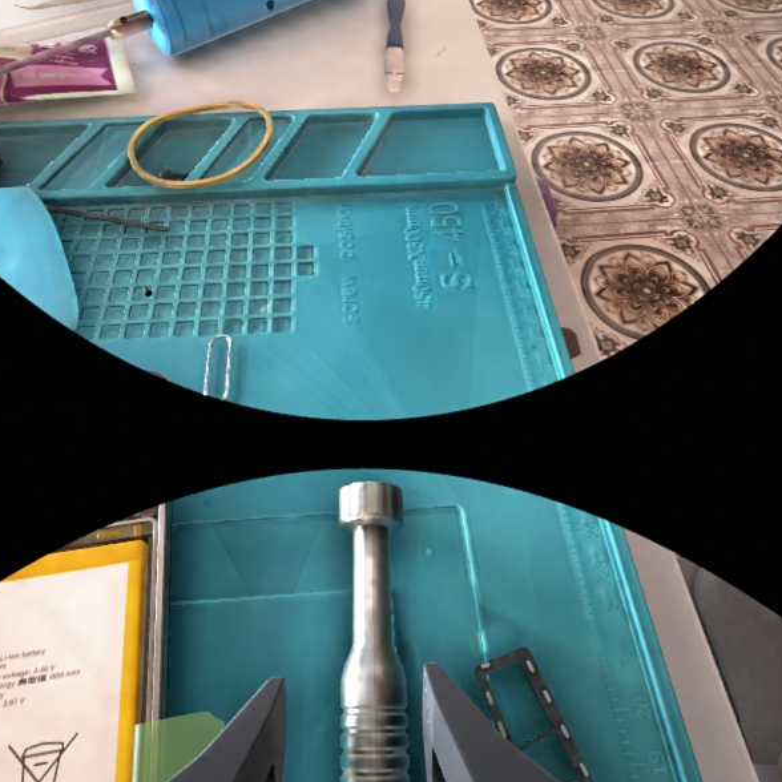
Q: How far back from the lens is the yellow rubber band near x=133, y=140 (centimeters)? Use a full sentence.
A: The estimated depth of the yellow rubber band from the camera is 22.7 cm.
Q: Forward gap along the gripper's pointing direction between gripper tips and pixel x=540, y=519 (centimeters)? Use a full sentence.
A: Projected onto the approach axis, the distance from the fingertips to pixel x=540, y=519 comes to 4.0 cm.
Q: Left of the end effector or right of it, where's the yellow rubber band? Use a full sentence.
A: To center on the yellow rubber band, the arm must translate left.
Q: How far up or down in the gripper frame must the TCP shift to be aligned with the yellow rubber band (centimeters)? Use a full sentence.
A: In the gripper frame, the vertical correction needed to align with the yellow rubber band is 13.3 cm up.
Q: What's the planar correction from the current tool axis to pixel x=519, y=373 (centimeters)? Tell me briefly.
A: Shift 5.0 cm right and 5.2 cm up.
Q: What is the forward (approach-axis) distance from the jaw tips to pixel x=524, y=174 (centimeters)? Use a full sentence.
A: In the gripper's forward direction, the gap from the tips to pixel x=524, y=174 measures 14.2 cm.
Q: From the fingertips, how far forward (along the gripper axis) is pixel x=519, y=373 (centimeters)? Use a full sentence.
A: Along where the gripper points, the separation between its tips and pixel x=519, y=373 is 7.2 cm.
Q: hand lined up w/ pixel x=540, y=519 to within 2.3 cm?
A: No.
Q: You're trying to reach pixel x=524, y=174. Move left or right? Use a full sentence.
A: From the hand's current position, pixel x=524, y=174 is to the right.
